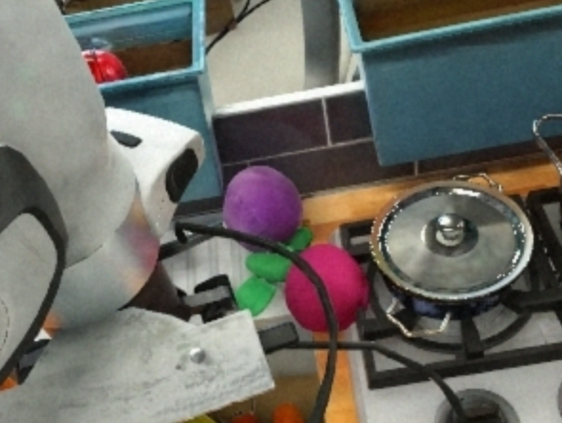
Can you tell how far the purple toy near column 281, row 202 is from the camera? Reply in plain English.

The camera is 515 mm from the purple toy near column 281, row 202.

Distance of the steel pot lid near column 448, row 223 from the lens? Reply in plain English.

The depth is 430 mm.

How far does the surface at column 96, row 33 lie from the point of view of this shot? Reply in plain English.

Estimated at 514 mm.

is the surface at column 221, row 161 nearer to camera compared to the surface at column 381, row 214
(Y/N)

N.

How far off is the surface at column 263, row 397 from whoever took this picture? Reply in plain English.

Its depth is about 563 mm.

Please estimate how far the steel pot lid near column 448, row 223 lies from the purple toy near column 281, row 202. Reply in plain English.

Straight line: 135 mm.

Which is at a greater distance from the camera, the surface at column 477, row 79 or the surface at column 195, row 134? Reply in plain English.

That would be the surface at column 477, row 79.

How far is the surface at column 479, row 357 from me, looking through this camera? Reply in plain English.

It's roughly 427 mm from the lens.

